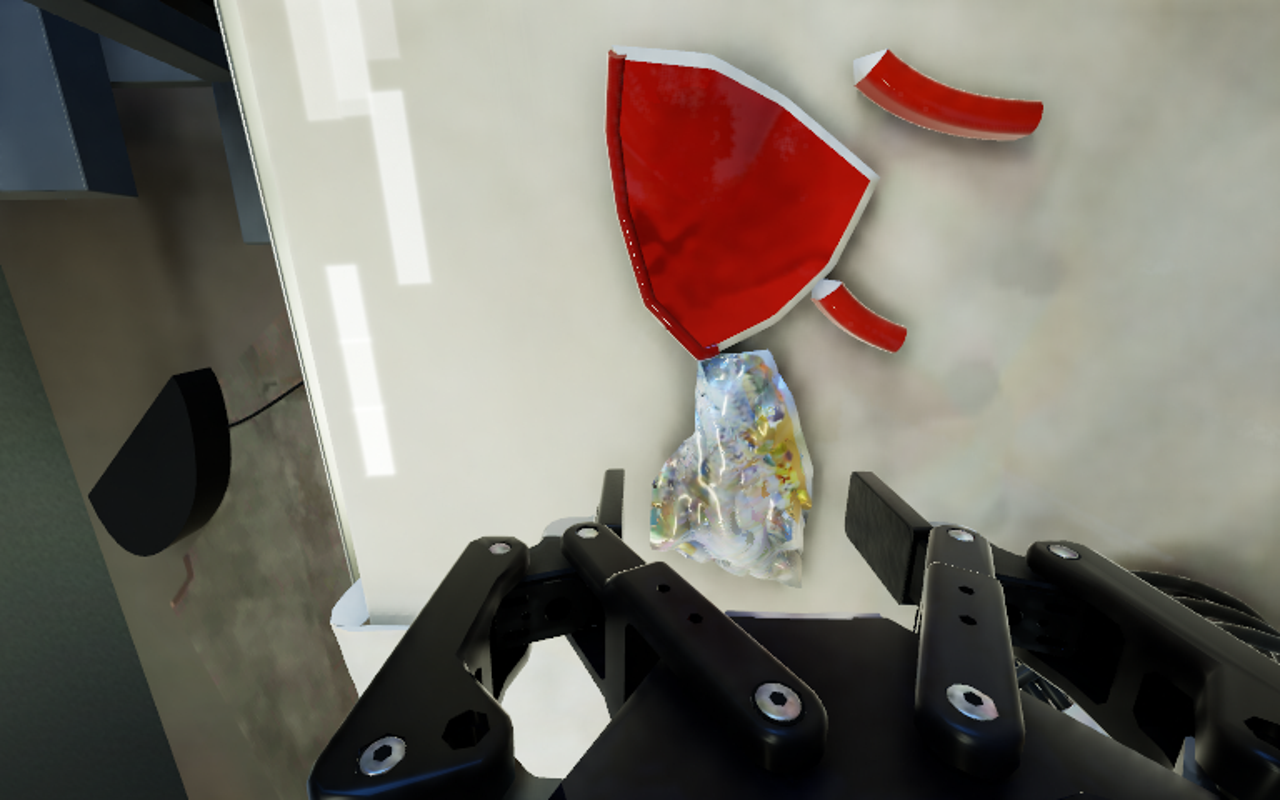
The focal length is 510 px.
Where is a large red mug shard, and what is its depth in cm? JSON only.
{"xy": [767, 222], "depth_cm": 16.1}
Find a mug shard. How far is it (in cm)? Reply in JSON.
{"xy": [879, 330], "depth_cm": 16.0}
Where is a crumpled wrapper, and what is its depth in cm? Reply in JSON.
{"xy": [740, 417], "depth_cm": 16.5}
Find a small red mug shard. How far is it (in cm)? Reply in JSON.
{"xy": [935, 107], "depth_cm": 14.5}
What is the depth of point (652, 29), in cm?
15.4
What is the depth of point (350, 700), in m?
1.28
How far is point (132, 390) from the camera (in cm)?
109.2
